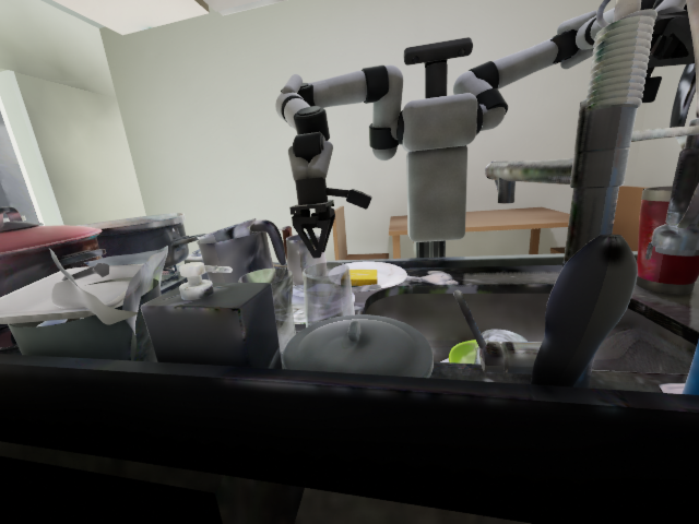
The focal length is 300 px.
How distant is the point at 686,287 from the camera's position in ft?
1.786

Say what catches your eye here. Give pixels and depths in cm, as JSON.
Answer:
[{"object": "grey metal jug", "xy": [245, 226], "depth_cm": 62.7}, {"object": "chrome tap", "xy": [591, 155], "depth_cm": 25.1}, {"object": "dark elongated utensil", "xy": [608, 288], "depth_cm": 16.9}]

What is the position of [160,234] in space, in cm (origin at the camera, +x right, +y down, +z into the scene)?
(-43.9, -6.4, 65.8)

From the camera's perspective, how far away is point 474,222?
2142mm

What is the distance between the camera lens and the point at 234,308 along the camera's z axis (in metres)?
0.231

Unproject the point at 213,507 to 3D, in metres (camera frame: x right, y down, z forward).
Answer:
(-0.127, 0.226, 0.267)

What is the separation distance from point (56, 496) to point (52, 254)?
0.276 meters

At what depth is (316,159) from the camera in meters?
0.535

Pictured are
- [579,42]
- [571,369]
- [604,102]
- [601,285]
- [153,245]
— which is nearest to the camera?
[601,285]

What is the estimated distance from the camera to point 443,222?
0.954m

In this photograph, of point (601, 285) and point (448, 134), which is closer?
point (601, 285)

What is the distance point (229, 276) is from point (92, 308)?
1.141 ft

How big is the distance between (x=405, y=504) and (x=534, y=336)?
0.419 m

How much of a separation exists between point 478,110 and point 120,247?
956 mm

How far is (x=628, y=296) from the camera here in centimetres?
17.2

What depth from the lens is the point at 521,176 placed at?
0.357 meters

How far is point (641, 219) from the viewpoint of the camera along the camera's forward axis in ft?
1.845

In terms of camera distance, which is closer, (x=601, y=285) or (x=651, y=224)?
(x=601, y=285)
